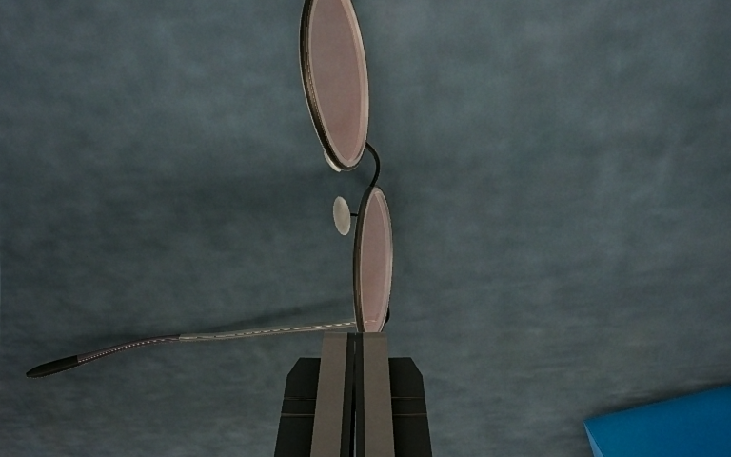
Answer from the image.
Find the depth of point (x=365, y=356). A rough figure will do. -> I'd say 12 centimeters.
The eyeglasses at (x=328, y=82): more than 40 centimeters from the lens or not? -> No.
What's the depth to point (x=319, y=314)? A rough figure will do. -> I'd estimate 25 centimeters.
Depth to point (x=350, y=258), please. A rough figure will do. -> It's 24 centimeters away.
